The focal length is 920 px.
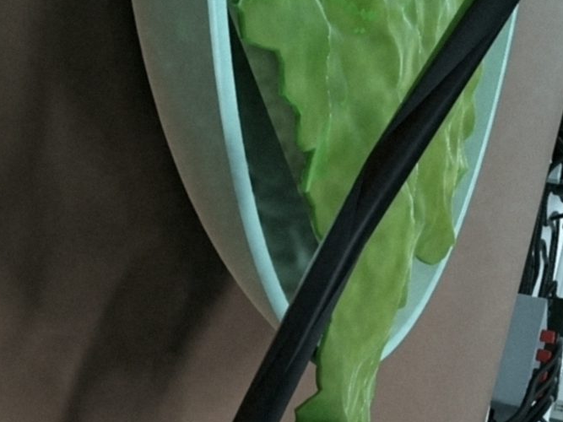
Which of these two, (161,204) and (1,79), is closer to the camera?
(1,79)

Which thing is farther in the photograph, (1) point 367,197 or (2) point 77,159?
(2) point 77,159

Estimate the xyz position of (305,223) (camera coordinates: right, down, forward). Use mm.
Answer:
(5, 3, 196)

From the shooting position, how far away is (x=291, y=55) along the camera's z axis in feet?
0.390

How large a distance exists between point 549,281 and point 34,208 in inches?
34.34

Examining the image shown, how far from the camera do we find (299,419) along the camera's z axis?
0.136m

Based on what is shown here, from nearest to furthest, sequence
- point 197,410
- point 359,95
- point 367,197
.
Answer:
point 367,197 < point 359,95 < point 197,410

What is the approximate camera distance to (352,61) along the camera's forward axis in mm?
143

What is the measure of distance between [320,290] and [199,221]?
74 mm

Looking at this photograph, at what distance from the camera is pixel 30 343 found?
5.03 inches

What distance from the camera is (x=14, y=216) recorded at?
0.395ft

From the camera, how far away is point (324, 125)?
13.2 cm

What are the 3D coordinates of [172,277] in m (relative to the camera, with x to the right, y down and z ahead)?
(-0.020, 0.012, 0.164)

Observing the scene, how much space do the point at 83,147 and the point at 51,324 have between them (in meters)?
0.026

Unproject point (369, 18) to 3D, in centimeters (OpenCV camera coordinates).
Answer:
(1.4, -3.0, 14.5)

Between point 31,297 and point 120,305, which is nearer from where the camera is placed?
point 31,297

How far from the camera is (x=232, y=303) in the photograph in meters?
0.191

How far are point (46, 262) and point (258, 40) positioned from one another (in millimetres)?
44

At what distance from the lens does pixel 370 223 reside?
99 millimetres

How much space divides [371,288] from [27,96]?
0.062m

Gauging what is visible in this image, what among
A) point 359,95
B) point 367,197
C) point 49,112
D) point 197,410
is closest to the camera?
point 367,197

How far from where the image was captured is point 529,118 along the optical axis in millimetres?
562

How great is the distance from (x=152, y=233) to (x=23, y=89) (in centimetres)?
4.3
